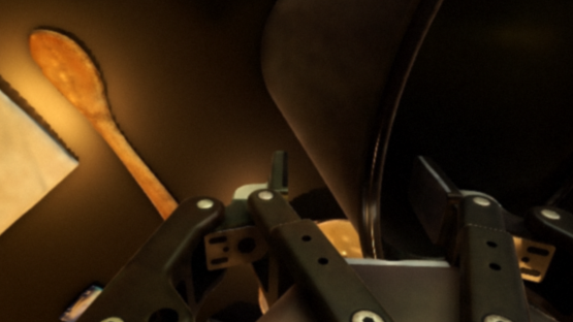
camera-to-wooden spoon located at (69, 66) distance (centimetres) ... 31.7
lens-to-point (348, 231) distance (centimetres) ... 49.6
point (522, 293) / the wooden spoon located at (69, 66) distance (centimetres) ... 34.9
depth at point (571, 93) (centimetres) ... 30.9
